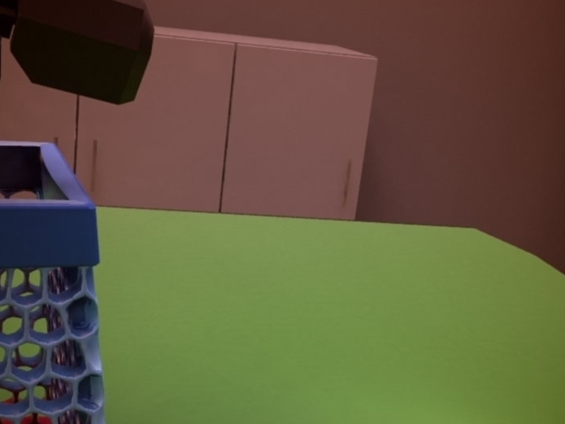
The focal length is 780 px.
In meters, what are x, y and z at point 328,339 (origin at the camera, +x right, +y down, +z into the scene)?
(0.031, 0.085, 0.523)

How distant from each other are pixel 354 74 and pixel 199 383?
1802mm

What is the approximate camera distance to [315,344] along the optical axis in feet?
1.683

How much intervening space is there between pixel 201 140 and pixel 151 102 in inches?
6.55

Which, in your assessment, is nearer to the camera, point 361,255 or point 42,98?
point 361,255

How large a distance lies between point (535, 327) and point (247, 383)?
0.253 m

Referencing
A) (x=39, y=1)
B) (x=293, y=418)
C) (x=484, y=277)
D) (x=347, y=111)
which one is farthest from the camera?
(x=347, y=111)

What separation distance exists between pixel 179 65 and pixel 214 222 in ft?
4.505

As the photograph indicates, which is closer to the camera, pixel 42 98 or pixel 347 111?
pixel 42 98

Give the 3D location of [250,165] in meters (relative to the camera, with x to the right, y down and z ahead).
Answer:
(-0.088, -0.129, 2.175)

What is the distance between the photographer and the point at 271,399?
1.428 feet

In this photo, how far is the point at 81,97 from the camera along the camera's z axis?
6.671 feet

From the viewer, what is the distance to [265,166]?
2184 millimetres

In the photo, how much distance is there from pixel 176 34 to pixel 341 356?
1.751 meters

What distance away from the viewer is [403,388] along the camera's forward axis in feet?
1.532

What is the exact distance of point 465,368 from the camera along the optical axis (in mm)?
505

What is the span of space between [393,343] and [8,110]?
1706 mm

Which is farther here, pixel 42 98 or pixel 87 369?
pixel 42 98

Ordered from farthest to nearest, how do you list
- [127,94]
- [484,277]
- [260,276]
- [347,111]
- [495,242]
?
[347,111]
[495,242]
[484,277]
[260,276]
[127,94]

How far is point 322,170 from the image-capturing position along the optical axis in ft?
7.285

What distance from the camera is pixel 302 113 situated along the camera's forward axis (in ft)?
7.097

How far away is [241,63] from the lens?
6.864 ft

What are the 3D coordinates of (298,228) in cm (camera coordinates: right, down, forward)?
(1.6, 1.6, 77.8)
